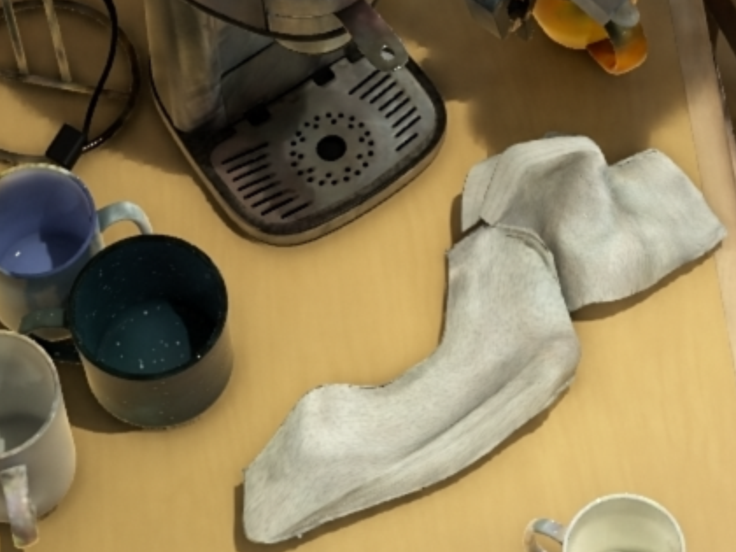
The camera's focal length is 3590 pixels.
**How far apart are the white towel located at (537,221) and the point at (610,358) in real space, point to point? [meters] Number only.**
0.11

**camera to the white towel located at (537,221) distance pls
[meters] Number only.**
2.44

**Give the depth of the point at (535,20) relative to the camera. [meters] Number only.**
2.54

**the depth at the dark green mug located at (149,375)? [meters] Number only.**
2.33

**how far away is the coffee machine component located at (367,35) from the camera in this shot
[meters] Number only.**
2.22

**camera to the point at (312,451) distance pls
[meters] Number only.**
2.35

